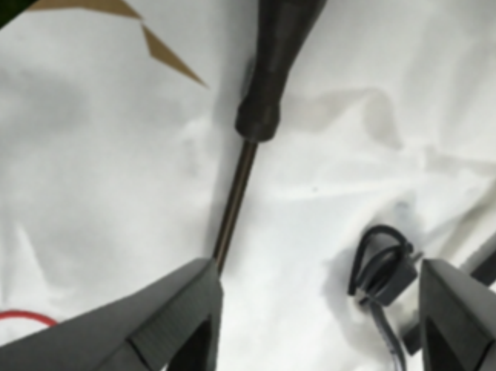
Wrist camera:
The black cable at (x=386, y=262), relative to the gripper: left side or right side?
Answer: right
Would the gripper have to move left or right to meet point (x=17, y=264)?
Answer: left
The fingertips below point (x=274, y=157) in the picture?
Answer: yes
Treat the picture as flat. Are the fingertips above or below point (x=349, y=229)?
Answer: below
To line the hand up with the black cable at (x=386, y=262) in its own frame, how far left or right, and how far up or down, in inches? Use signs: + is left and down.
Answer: (-1.0, 2.6)
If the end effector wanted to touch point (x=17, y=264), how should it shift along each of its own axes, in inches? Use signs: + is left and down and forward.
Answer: (4.9, 2.3, 3.9)
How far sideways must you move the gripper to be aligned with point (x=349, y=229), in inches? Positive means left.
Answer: -0.4
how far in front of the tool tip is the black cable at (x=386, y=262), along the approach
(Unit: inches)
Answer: 4.3
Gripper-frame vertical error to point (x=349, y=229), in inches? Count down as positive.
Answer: 2.1
